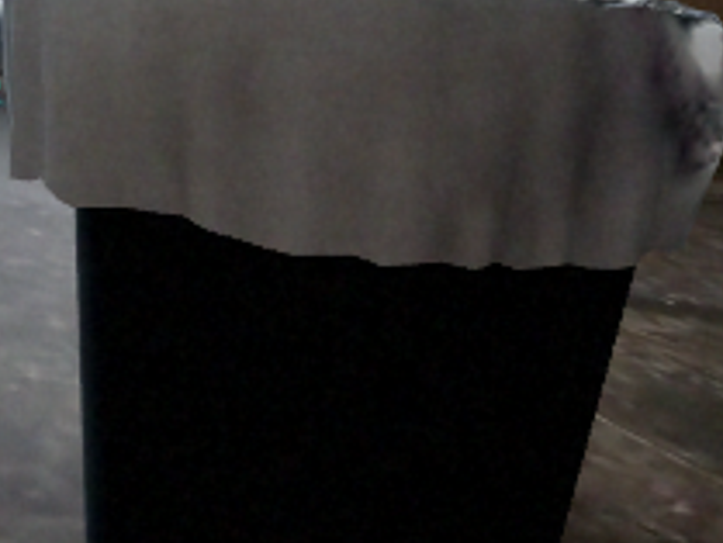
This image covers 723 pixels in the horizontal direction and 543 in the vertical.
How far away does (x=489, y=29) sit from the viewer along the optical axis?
16.21 inches

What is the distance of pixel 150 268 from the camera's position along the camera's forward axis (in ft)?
1.537

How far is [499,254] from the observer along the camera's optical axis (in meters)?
0.435

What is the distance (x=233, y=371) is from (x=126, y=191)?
0.219 ft

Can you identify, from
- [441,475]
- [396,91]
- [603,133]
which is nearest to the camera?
[396,91]

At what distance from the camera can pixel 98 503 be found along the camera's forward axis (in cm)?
52.2

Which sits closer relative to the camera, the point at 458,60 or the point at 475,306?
the point at 458,60

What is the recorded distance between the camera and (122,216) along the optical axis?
474 mm

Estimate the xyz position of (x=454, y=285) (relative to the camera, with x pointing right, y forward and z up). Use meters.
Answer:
(0.029, 0.448, -0.004)

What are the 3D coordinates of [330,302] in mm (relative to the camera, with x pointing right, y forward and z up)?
(-9, 446, -10)

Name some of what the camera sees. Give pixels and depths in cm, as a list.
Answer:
- round waste bin (396, 133): 41.4 cm

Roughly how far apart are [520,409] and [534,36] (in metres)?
0.130

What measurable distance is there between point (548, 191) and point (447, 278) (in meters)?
0.042

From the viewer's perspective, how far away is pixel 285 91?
415 millimetres

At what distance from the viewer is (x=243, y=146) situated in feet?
1.384

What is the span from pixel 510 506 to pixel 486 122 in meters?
0.147

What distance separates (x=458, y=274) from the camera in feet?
1.465
